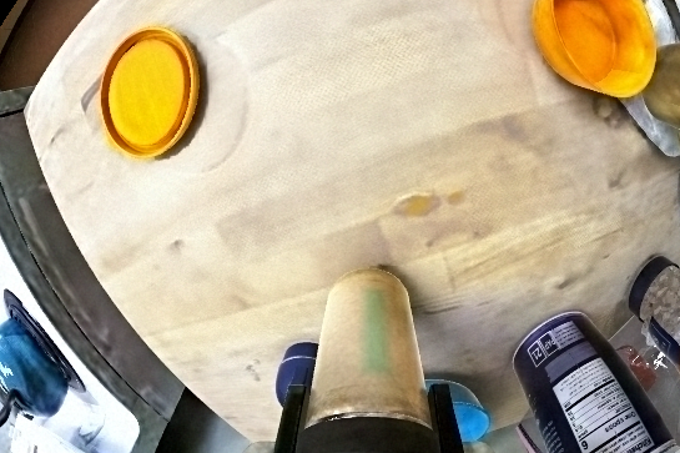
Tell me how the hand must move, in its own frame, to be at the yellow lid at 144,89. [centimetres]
Left by 12.9 centimetres, up by 13.0 centimetres, forward by 7.7 centimetres
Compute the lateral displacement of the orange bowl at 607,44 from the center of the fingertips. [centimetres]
Right by 14.3 centimetres
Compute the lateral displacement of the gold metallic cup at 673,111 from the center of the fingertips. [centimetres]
Right by 18.2 centimetres
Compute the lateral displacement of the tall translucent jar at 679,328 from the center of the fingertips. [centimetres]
Right by 23.1 centimetres
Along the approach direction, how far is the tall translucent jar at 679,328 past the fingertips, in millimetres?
11 millimetres
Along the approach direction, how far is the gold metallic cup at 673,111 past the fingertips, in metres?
0.050 metres
